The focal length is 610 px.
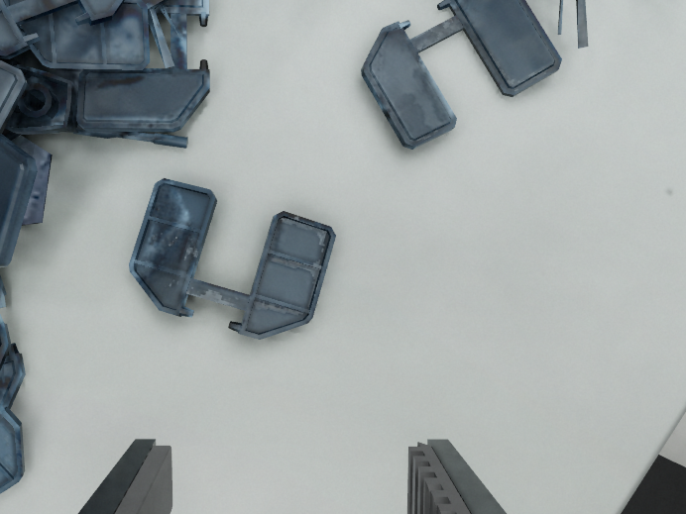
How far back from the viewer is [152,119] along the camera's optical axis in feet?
0.65

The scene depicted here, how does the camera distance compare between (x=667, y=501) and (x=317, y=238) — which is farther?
(x=667, y=501)

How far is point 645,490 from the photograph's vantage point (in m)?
0.60

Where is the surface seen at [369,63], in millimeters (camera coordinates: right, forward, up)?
(9, 215, 67)

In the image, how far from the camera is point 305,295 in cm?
20.6

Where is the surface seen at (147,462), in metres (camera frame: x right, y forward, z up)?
(-0.031, 0.095, -0.033)

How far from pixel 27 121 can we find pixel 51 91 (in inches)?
0.53

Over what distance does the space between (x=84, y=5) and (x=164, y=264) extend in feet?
0.28

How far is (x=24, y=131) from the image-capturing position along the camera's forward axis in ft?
0.62

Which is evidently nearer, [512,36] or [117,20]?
[117,20]

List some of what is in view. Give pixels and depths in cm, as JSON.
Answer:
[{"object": "loose dark grey panel", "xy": [494, 40], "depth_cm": 22.3}]

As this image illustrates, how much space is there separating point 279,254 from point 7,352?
0.308 ft

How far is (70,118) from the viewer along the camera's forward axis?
0.636 ft

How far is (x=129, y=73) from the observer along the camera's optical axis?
0.660 feet

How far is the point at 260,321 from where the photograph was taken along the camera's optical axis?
0.20 meters

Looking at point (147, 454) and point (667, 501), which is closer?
point (147, 454)

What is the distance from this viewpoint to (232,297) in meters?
0.20
